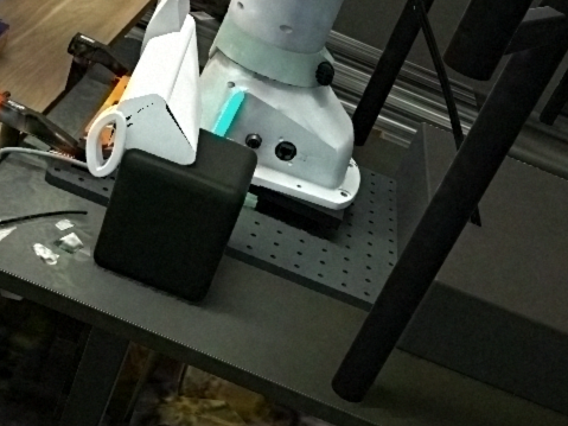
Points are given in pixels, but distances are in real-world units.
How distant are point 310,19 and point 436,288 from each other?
0.965 feet

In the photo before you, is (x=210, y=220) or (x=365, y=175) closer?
(x=210, y=220)

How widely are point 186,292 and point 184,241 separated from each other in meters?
0.053

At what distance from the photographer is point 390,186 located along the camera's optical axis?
110.7 cm

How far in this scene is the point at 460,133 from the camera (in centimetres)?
86.3

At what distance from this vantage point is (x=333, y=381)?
0.749 meters

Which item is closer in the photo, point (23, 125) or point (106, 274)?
point (106, 274)

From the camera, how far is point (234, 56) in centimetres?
88.2

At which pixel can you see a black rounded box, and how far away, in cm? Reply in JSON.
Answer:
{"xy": [197, 214], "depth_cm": 72.1}

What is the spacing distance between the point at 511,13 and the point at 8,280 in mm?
465

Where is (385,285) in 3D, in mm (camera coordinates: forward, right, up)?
(698, 82, -58)

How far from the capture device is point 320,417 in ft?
2.420

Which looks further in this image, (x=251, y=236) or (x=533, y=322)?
(x=251, y=236)

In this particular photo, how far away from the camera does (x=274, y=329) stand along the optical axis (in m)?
0.787

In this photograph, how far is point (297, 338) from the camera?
0.788 meters

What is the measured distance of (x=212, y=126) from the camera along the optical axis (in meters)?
0.905

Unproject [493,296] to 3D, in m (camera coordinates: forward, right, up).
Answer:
(0.804, 0.193, -0.076)

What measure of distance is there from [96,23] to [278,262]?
0.754m
